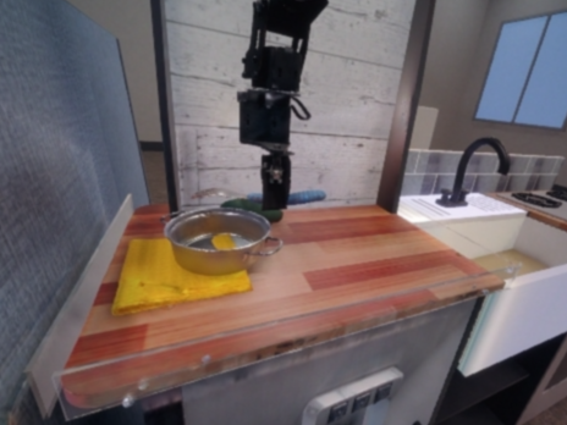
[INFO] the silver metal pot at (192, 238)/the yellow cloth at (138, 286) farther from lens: The silver metal pot
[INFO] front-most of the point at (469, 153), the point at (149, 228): The point at (149, 228)
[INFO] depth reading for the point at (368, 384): 278mm
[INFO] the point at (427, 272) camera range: 288mm
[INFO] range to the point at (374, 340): 265mm
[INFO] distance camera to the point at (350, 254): 319mm
